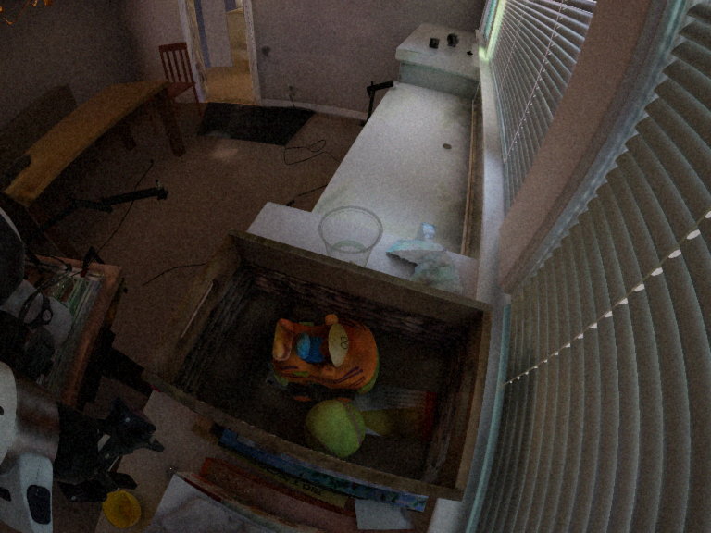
### Could you check if the clear container at (352, 232) is closer to the camera than 110cm?
A) No B) Yes
B

### Which of the blue book at (322, 478) and the brown container at (430, 345) is the camera farther from?
A) the blue book B) the brown container
B

### The clear container at (352, 232) to the tennis ball at (326, 430), how far?
A) 17.1cm B) 31.9cm
B

### Which has the larger distance to the camera, the spot at pixel (453, 410) or the spot at pixel (276, 390)?
A) the spot at pixel (453, 410) B) the spot at pixel (276, 390)
B

### Could you estimate how far the white tag at (388, 513) is from the camera?
A) 27.7cm B) 51.1cm C) 94.2cm
A

